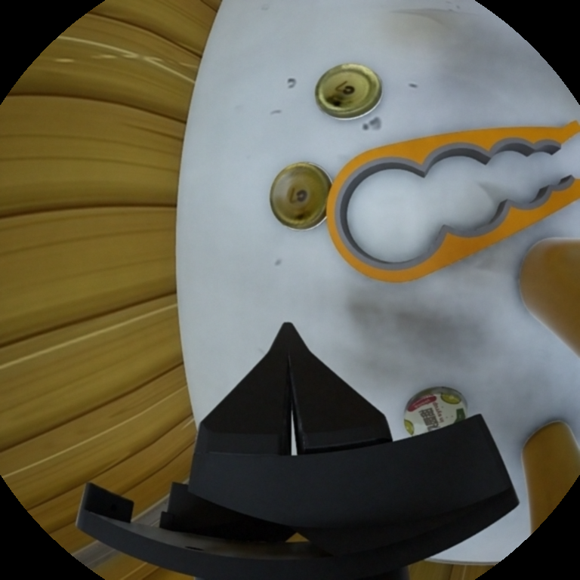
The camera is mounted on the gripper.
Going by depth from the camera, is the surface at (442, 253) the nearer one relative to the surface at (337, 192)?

yes

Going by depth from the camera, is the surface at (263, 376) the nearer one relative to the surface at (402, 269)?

yes

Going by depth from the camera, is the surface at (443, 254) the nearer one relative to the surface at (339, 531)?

no

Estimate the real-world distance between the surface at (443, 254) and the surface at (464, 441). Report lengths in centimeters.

12

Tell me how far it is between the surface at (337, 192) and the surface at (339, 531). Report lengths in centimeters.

17

